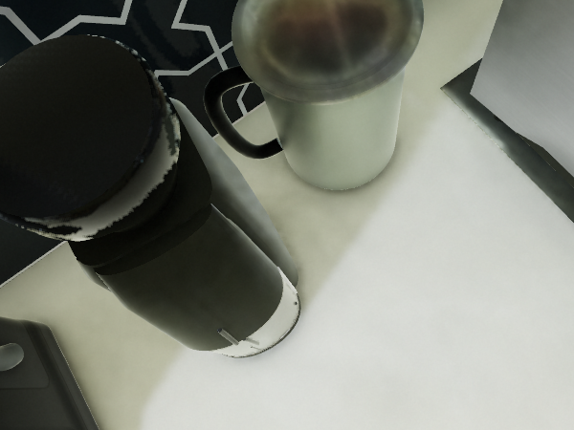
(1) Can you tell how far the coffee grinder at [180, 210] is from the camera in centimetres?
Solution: 26.6 cm
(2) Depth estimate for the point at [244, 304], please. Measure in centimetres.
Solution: 32.1 cm
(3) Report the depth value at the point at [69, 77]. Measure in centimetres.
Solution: 21.8 cm
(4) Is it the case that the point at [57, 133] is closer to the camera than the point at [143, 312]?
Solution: yes
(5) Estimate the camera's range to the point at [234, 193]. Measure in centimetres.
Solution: 29.2 cm
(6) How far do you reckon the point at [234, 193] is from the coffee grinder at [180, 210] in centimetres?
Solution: 3.9 cm
